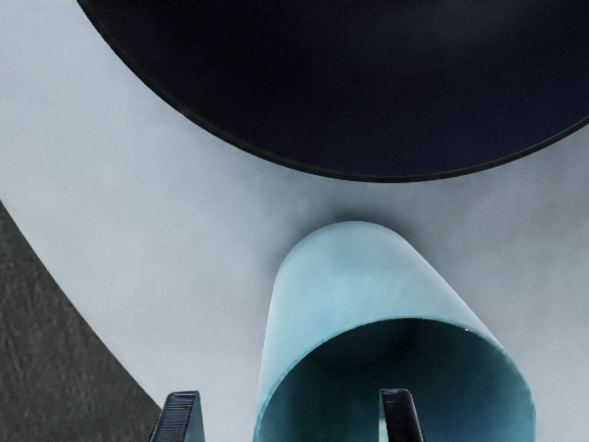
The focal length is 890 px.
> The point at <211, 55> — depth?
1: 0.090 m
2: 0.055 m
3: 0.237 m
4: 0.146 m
3: 0.237 m
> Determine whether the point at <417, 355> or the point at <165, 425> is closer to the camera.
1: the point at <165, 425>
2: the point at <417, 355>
1: the point at <165, 425>
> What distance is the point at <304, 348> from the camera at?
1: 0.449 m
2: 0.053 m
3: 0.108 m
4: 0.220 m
4: 0.220 m
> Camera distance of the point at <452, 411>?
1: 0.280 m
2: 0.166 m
1: 0.280 m
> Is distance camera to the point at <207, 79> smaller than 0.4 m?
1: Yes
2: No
1: Yes
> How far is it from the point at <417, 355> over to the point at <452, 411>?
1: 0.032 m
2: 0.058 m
1: 0.032 m
